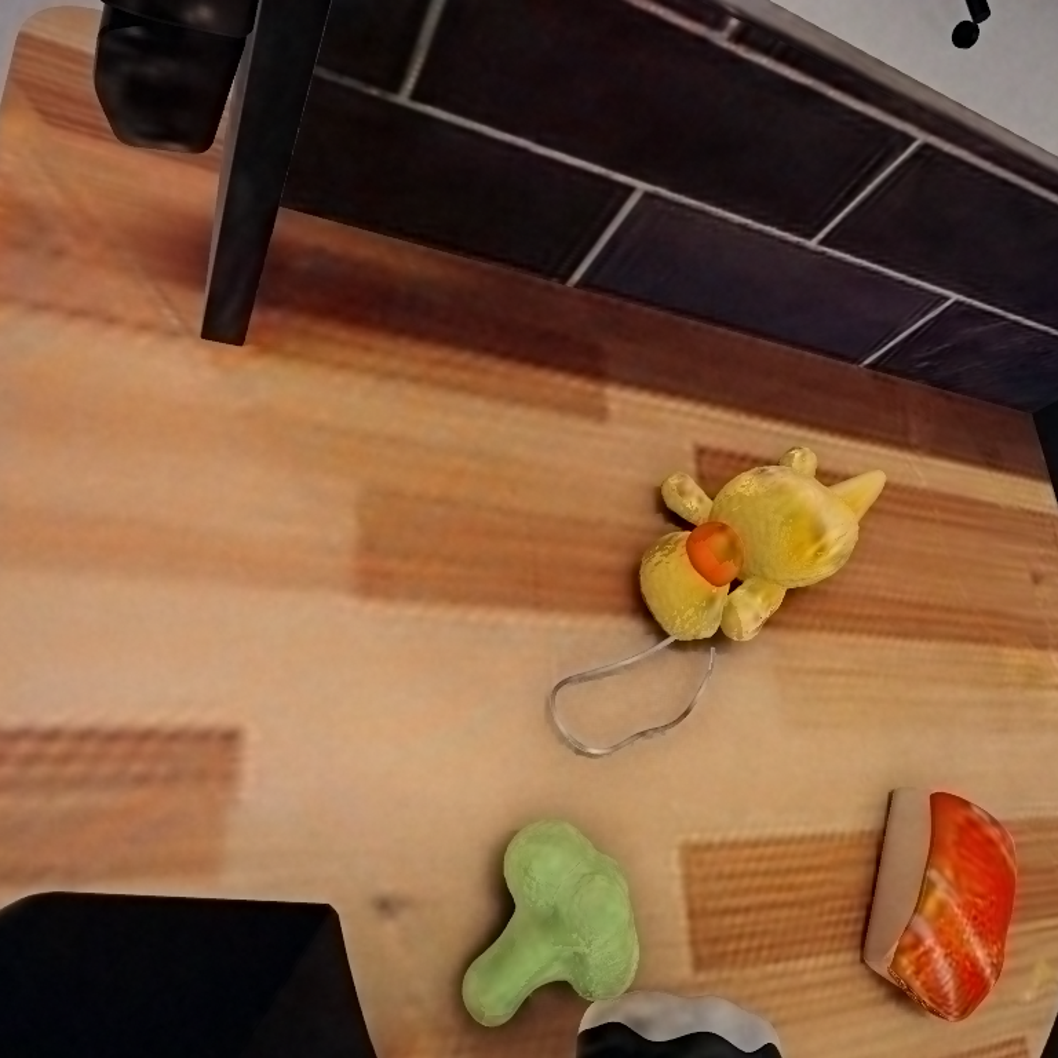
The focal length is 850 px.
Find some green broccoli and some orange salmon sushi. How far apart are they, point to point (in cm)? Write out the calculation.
Green broccoli: at (588, 915), depth ≈ 17.3 cm
Orange salmon sushi: at (967, 858), depth ≈ 22.9 cm
Offset in the image plane ≈ 10.1 cm
Depth offset = 22.9 - 17.3 = 5.6 cm
Distance = √(offset in the image plane² + depth offset²) = √(10.1² + 5.6²) = 11.5 cm
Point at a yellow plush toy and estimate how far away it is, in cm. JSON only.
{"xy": [801, 517], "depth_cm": 23.4}
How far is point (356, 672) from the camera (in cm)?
19.5
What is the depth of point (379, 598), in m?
0.204
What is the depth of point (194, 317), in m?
0.207
